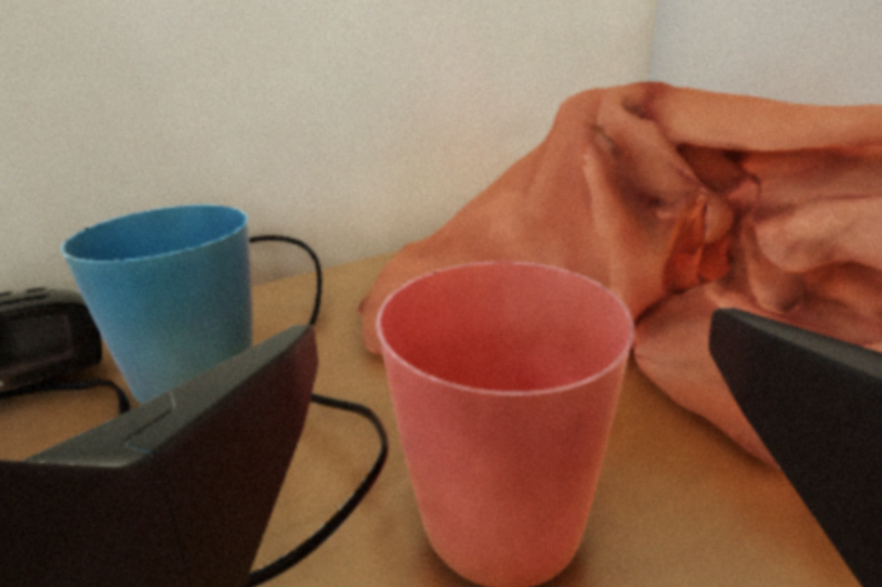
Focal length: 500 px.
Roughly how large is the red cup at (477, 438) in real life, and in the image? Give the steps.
Physical size ≈ 10.1 cm
Edge pixels: (446, 564), (521, 262)
Size in the image = √((521 − 446)² + (564 − 262)²) = 311 px
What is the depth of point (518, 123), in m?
0.485
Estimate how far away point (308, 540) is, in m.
0.132
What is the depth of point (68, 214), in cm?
31.6
